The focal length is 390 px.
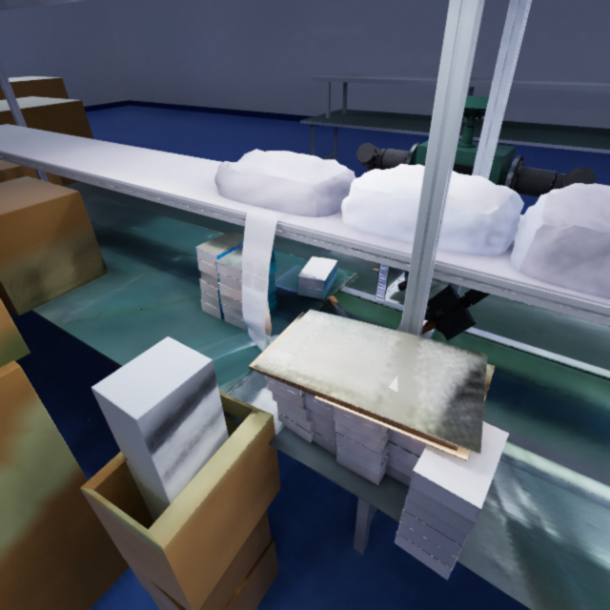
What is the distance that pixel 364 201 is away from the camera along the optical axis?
946 mm

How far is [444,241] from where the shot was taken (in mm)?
875

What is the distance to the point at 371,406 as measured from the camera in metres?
0.740

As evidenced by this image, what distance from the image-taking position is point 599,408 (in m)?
1.065

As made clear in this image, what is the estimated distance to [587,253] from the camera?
0.705m

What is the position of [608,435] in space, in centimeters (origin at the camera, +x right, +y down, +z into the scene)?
(77.5, 33.2, 99.4)

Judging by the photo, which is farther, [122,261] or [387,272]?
[122,261]

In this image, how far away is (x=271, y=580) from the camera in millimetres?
1358

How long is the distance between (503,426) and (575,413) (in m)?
0.213

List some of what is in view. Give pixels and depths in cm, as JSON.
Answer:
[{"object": "white bag", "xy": [325, 186], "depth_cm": 103.9}, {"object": "cardboard sheets", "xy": [315, 338], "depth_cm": 94.5}, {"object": "box stacks", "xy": [214, 306], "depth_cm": 140.5}]

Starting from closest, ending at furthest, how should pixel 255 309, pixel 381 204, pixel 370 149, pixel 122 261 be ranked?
pixel 381 204
pixel 255 309
pixel 370 149
pixel 122 261

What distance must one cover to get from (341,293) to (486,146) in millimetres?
735

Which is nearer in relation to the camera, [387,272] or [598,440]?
[598,440]

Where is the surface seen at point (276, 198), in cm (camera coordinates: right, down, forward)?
(-7.8, -29.5, 108.1)

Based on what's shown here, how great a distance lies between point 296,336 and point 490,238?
49.1cm

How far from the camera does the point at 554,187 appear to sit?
1.333 meters

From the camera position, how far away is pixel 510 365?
1.209m

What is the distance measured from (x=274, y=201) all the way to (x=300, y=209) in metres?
0.082
